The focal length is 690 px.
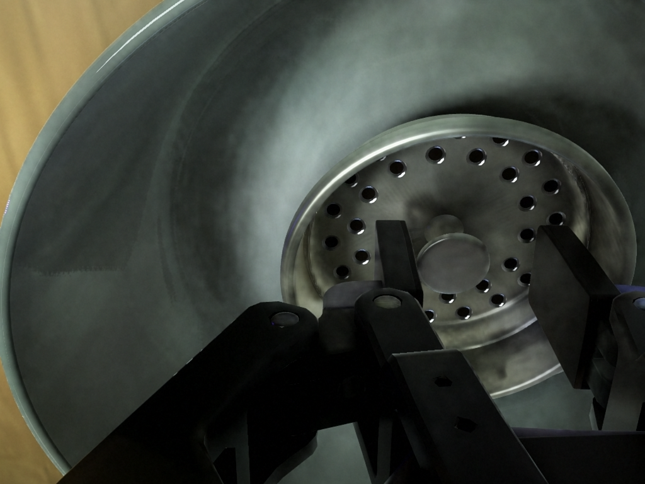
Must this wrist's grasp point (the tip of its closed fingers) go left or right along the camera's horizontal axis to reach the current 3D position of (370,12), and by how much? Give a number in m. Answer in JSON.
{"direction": "left", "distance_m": 0.025}

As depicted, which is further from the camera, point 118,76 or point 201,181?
point 201,181

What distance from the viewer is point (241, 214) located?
183mm

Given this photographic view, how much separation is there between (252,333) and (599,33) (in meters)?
0.102

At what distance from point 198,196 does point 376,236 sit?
51 millimetres

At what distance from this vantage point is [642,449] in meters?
0.092

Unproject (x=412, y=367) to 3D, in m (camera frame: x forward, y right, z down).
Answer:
(0.096, 0.013, 0.017)

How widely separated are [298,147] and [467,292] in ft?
0.204

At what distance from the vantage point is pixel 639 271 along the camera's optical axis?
0.627 feet

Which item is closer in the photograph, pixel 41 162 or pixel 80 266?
pixel 41 162

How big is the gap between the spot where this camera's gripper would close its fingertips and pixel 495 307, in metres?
0.031

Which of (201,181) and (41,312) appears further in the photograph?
(201,181)

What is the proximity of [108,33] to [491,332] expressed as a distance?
12.5 cm

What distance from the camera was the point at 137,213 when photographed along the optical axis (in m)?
0.167

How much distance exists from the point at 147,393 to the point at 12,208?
8.1 cm

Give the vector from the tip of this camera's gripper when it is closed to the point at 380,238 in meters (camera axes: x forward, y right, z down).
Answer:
(-0.016, -0.022, -0.005)

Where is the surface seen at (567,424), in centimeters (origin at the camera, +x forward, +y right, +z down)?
(20.5, 7.3, 5.4)

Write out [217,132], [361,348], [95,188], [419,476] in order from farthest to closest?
[217,132]
[95,188]
[361,348]
[419,476]

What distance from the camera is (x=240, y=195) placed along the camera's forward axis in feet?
0.589

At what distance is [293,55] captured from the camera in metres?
0.156

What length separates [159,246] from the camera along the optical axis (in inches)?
7.02

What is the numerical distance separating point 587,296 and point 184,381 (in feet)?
0.254

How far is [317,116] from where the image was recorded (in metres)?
0.166

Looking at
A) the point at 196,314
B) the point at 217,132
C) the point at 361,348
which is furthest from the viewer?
the point at 196,314

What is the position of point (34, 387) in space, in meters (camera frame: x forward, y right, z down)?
(0.136, -0.057, 0.029)

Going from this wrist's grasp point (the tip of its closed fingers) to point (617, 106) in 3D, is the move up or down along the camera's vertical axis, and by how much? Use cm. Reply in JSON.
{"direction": "up", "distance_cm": 3.6}

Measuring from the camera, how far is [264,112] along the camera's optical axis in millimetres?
165
